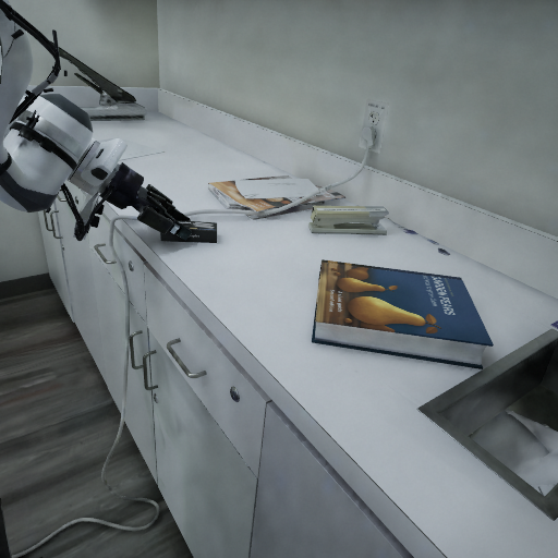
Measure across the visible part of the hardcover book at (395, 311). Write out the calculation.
True size ≈ 24.1 cm
Edges: (316, 299), (483, 325)
Size in pixels = sqrt((483 - 316)^2 + (325 - 299)^2) = 169 px
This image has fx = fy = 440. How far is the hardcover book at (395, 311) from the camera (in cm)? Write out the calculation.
Distance from the camera = focal length * true size / size in pixels = 440 * 24.1 / 169 = 62.7 cm
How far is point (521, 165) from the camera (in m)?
0.83
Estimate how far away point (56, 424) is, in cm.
151.6
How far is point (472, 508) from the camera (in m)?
0.42
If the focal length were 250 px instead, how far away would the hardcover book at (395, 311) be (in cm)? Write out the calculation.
Distance from the camera = focal length * true size / size in pixels = 250 * 24.1 / 169 = 35.7 cm
